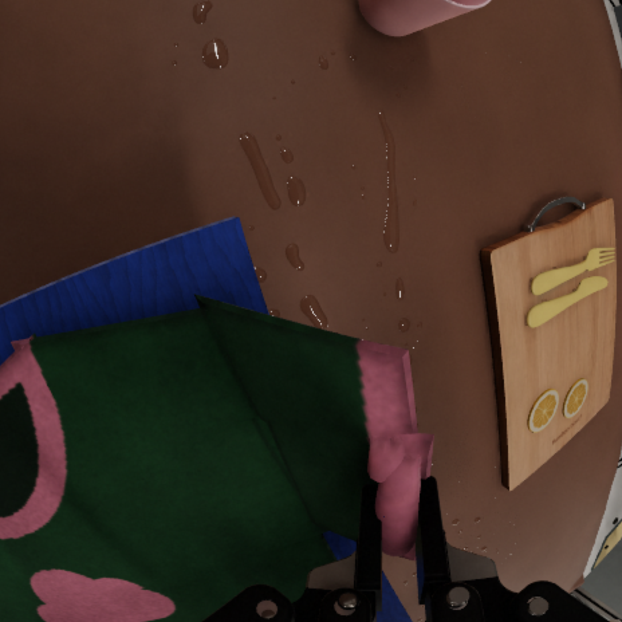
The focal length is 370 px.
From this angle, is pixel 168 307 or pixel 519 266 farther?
pixel 519 266

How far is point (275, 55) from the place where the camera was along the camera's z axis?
214mm

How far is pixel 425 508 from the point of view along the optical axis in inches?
3.65

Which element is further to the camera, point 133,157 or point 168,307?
point 133,157

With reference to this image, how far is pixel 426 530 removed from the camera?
86 mm

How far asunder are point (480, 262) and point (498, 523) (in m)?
0.407

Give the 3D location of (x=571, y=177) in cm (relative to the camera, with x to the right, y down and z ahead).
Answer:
(28.9, -14.6, 32.6)

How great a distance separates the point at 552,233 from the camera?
1.023 feet

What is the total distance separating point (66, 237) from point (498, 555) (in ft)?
2.299

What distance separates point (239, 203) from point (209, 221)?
2.3 centimetres

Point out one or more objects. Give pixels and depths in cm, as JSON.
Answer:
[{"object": "yellow fork", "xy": [536, 283], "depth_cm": 31.1}, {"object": "wooden cutting board", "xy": [530, 370], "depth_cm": 34.8}, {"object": "yellow knife", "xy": [595, 284], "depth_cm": 35.3}]

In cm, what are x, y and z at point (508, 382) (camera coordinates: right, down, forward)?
(19.8, 7.9, 34.0)

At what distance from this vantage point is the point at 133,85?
0.193 meters

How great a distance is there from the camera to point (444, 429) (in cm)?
34.7

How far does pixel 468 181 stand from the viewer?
0.284 m

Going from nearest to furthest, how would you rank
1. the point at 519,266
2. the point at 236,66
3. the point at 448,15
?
the point at 448,15, the point at 236,66, the point at 519,266

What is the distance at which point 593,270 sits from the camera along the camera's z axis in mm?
351

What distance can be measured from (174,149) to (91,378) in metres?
0.153
